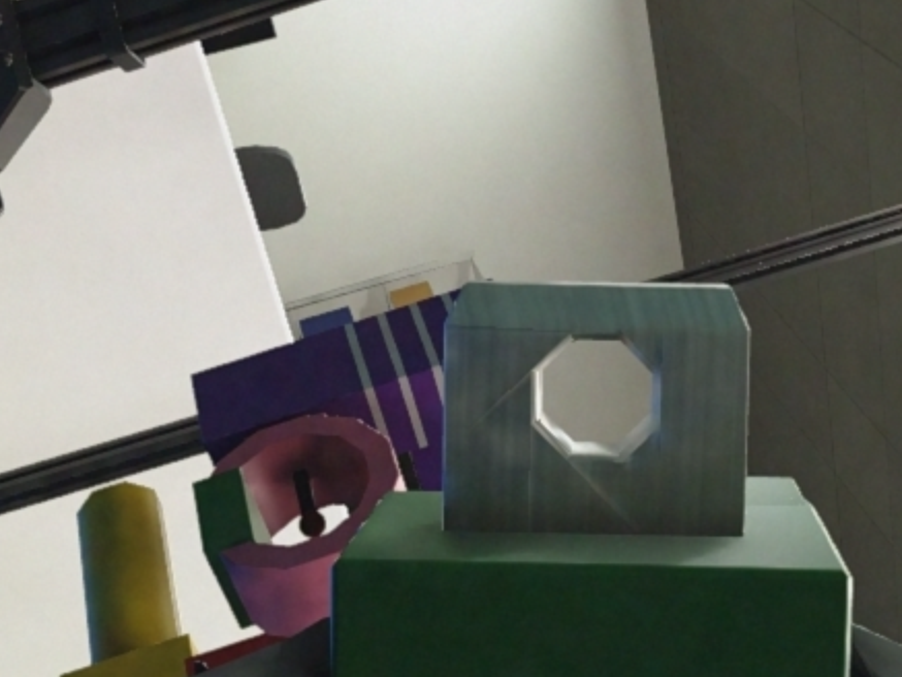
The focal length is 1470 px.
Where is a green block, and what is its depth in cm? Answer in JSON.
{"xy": [711, 634], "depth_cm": 13.4}
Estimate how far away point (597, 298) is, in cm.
14.5
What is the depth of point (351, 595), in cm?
13.5
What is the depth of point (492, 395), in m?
0.144
